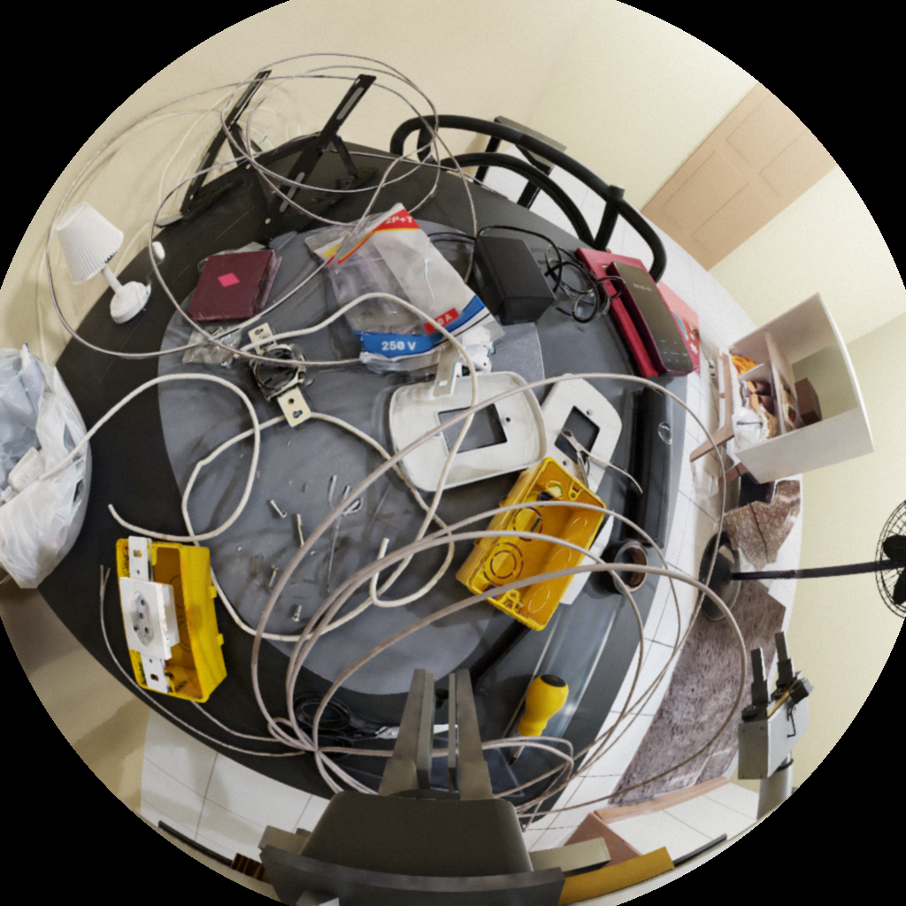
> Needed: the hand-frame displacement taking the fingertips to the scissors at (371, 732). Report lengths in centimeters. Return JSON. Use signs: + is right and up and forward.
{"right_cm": -5.6, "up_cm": -12.8, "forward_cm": 6.8}
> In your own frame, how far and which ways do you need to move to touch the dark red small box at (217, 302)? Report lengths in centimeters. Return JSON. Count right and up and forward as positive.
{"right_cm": -19.7, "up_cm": 20.2, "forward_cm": 13.1}
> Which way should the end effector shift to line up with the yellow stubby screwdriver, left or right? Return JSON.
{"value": "right"}
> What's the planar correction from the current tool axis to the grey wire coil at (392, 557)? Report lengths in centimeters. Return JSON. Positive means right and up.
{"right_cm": -2.4, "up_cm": 3.1}
